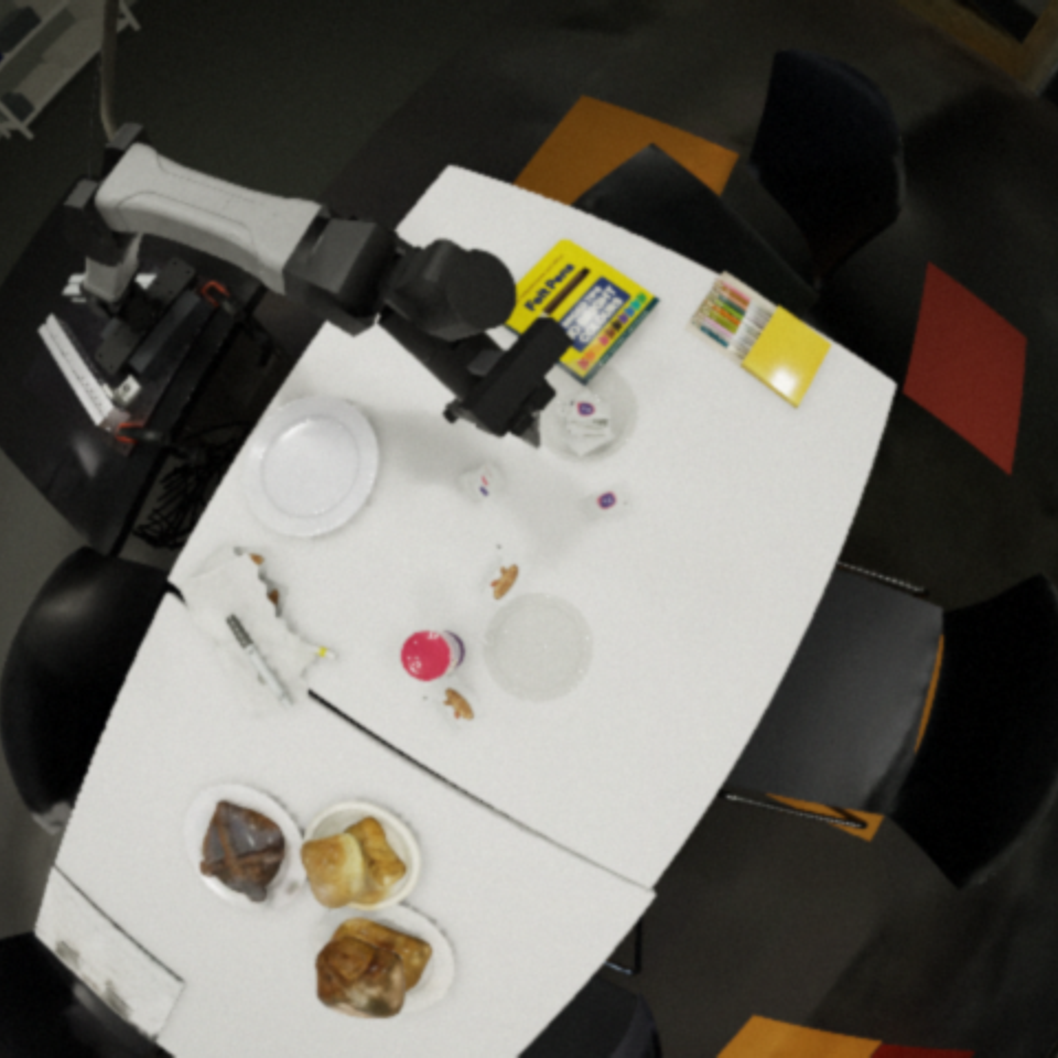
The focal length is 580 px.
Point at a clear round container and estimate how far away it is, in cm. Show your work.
Location: (523, 662)
Edge pixels: (537, 593), (537, 703)
Apparent size = 703 − 593 = 110 px
Real size ≈ 12.5 cm
Depth = focal length × real size / apparent size = 580 × 12.5 / 110 = 65.9 cm
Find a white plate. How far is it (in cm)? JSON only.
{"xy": [422, 995], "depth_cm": 58.0}
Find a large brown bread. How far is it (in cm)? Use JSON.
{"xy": [355, 966], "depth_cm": 53.1}
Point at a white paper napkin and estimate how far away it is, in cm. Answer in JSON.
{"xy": [203, 591], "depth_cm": 69.1}
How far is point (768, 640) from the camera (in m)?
0.616
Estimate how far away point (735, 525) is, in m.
0.645
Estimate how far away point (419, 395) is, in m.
0.724
